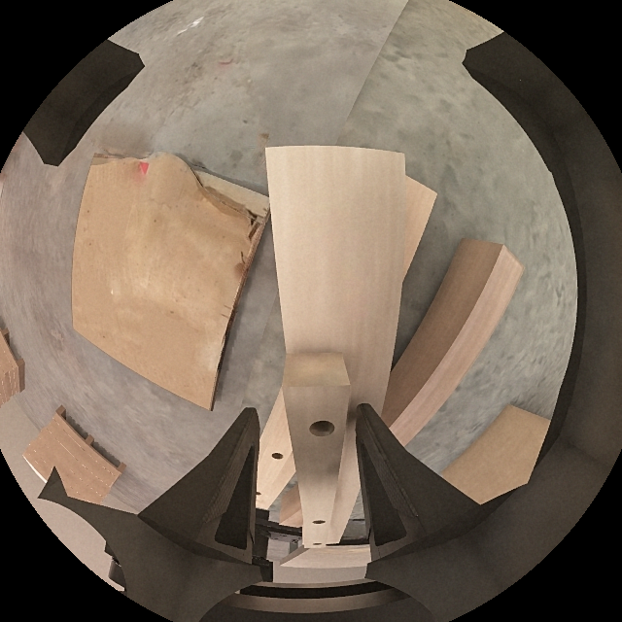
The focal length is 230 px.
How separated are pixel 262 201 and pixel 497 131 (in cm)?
74.6

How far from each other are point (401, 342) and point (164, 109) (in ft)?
4.265

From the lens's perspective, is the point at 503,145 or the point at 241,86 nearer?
the point at 503,145

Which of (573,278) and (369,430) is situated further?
(573,278)

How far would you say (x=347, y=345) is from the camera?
8.8cm

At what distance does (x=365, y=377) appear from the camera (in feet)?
0.306

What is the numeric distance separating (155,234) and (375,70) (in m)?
0.955

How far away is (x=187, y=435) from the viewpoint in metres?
1.288

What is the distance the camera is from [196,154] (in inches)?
29.21

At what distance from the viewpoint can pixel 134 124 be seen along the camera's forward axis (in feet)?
2.127

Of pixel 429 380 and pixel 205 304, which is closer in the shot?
pixel 429 380

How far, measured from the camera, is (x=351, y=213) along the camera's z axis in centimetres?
7.1

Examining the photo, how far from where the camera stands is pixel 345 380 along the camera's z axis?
7.2cm

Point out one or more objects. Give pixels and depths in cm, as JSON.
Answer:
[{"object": "flat tan sheet", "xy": [167, 284], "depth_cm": 83.6}]

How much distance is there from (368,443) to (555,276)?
0.883 feet

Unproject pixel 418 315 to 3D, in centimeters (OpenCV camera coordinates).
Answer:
(8.2, 0.3, 16.6)

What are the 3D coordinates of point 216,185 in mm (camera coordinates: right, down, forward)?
(-342, -454, 715)

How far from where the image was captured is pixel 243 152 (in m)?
0.751
